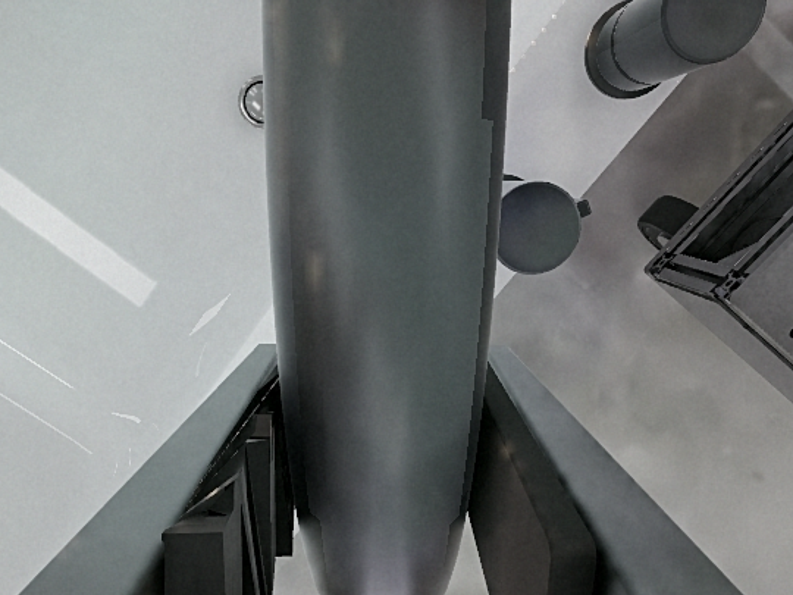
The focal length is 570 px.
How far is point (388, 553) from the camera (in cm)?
6.5
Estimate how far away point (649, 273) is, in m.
0.62
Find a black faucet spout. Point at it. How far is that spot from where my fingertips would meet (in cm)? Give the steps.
Where the fingertips would meet: pixel (381, 410), depth ≈ 8.7 cm
Black faucet spout: pixel (392, 232), depth ≈ 4.7 cm
Forward = object depth − fingertip depth = 4.7 − 8.7 = -4.0 cm
Right of the fingertips ≈ 0.0 cm
Down from the fingertips ≈ -1.8 cm
Total distance = √(forward² + right² + down²) = √((-4.0)² + 0.0² + (-1.8)²) = 4.4 cm
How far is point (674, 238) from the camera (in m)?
0.62
